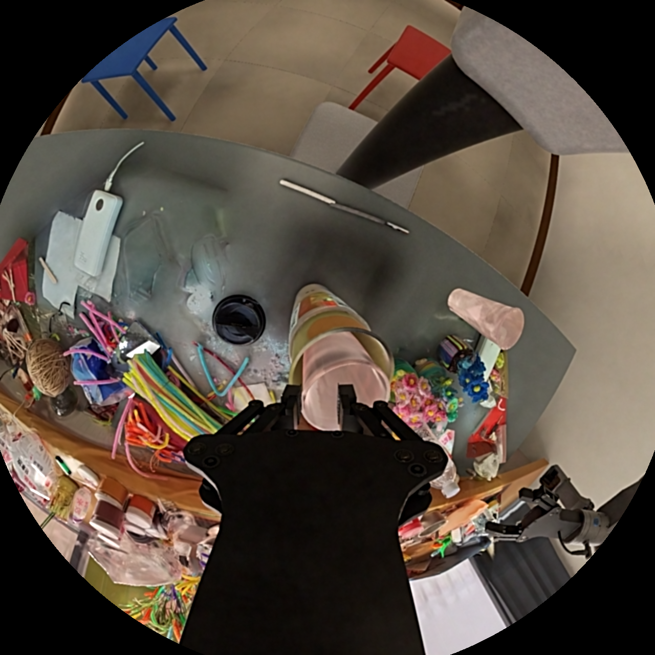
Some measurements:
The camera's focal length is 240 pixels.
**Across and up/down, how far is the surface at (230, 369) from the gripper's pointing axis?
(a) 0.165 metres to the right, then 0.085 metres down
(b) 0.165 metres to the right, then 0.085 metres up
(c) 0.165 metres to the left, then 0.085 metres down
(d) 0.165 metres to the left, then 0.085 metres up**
c

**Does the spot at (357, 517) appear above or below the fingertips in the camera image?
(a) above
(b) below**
b

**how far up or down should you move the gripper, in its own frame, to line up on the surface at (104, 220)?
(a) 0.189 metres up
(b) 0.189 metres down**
a

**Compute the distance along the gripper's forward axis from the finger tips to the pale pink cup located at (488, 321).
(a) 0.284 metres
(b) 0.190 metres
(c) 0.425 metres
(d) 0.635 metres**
b

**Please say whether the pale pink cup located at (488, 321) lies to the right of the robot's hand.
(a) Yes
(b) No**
a

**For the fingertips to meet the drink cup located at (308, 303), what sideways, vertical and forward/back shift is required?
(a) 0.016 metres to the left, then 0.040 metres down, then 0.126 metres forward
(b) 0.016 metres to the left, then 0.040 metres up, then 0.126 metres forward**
b

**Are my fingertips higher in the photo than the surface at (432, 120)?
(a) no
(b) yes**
a

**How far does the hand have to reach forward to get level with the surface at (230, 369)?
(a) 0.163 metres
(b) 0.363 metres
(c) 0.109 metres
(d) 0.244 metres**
d

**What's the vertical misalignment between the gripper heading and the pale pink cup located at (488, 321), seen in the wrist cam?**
0.011 metres up

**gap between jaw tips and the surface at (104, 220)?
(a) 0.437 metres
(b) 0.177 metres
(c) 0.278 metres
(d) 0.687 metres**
a

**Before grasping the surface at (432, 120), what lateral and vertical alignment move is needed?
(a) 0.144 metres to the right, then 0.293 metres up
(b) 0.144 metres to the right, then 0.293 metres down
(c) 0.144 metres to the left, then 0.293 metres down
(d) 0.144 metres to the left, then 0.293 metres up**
a

